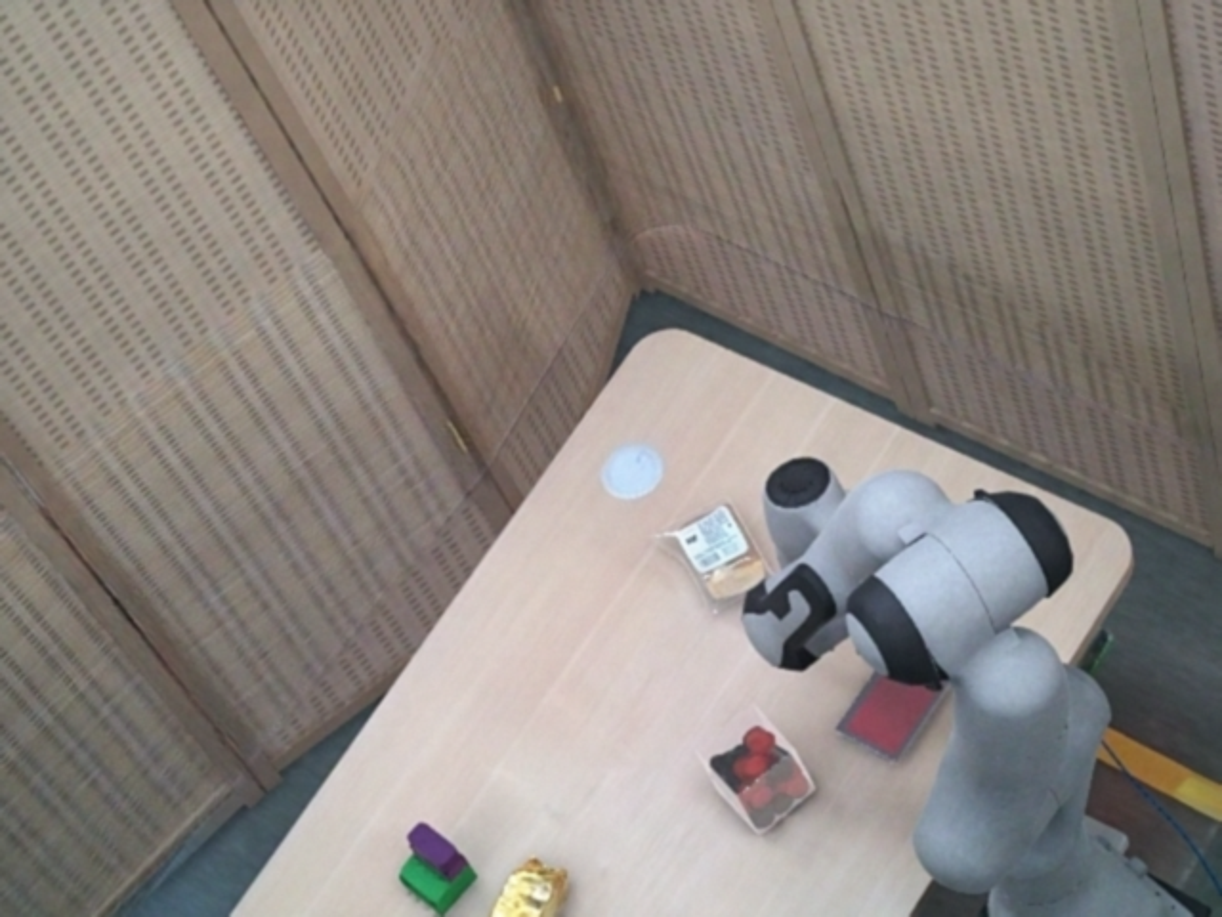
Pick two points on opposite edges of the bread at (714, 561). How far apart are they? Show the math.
Physical span ≈ 12.0 cm
Edge pixels: (687, 515), (738, 600)
Span in pixels = √((738 − 687)² + (600 − 515)²) = 99 px
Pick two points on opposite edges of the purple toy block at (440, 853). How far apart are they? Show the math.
Physical span ≈ 7.1 cm
Edge pixels: (411, 831), (461, 870)
Span in pixels = √((461 − 411)² + (870 − 831)²) = 63 px
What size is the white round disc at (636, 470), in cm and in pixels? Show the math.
Physical span ≈ 7.7 cm
Edge pixels: (601, 470), (663, 470)
Span in pixels = 663 − 601 = 62 px
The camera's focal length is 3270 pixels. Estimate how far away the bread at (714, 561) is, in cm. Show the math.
Distance from the camera = focal length × physical span / span in pixels = 3270 × 12.0 / 99 = 396.4 cm
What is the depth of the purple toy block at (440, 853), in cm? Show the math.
Distance from the camera = focal length × physical span / span in pixels = 3270 × 7.1 / 63 = 368.5 cm
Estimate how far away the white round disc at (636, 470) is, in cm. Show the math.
Distance from the camera = focal length × physical span / span in pixels = 3270 × 7.7 / 62 = 406.1 cm
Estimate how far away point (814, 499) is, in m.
3.331
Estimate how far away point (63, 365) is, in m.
3.849
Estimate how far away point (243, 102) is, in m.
3.732
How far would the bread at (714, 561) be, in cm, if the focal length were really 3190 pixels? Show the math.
Distance from the camera = focal length × physical span / span in pixels = 3190 × 12.0 / 99 = 386.7 cm
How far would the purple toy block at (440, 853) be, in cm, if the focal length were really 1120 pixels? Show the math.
Distance from the camera = focal length × physical span / span in pixels = 1120 × 7.1 / 63 = 126.2 cm
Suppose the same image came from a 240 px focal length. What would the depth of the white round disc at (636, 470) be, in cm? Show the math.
Distance from the camera = focal length × physical span / span in pixels = 240 × 7.7 / 62 = 29.8 cm
